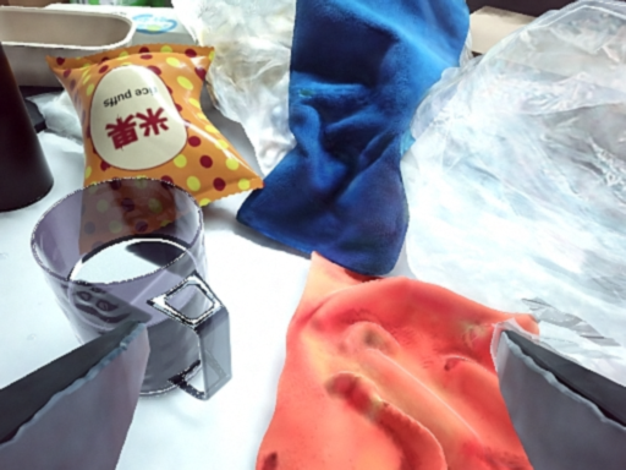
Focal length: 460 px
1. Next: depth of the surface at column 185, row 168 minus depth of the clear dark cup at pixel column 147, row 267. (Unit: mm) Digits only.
99
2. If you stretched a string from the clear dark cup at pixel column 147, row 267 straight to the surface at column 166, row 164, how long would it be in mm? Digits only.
122
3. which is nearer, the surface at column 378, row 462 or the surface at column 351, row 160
surface at column 378, row 462
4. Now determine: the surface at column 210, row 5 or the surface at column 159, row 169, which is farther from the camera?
surface at column 210, row 5
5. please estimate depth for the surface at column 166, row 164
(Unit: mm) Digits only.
350
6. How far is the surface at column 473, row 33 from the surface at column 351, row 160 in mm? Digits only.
252
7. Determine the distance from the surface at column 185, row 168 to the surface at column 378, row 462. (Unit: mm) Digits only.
245
